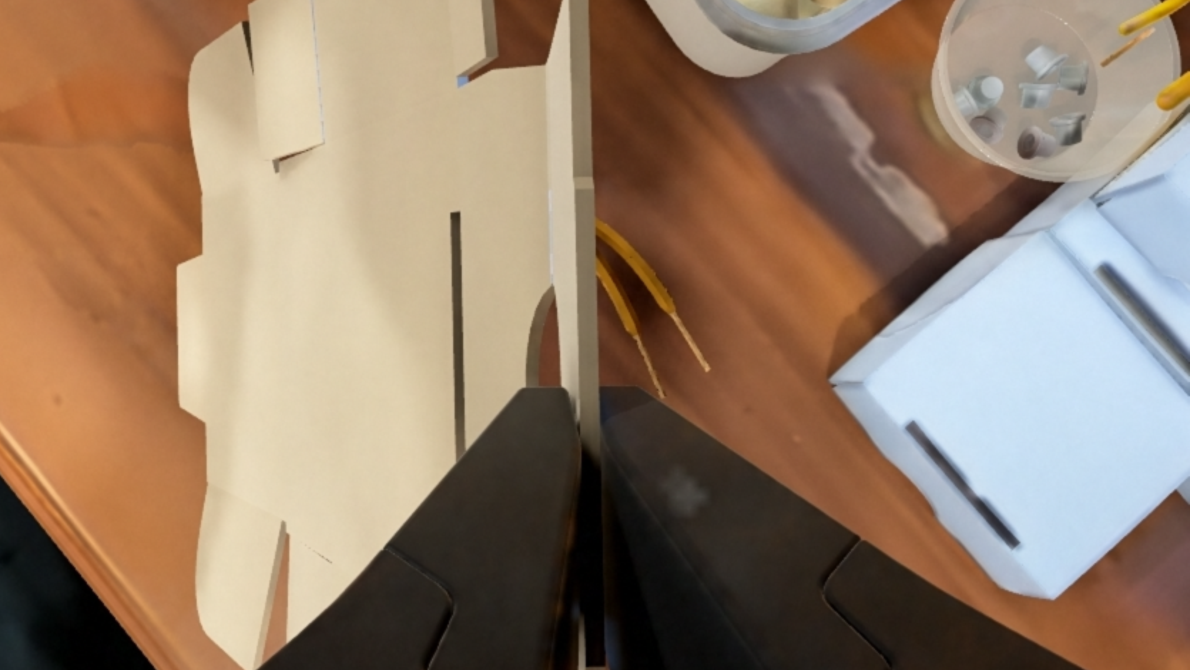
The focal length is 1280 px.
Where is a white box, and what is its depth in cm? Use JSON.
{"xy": [1016, 481], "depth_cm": 33.3}
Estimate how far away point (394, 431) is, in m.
0.188
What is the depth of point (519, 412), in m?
0.099
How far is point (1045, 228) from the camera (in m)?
0.340
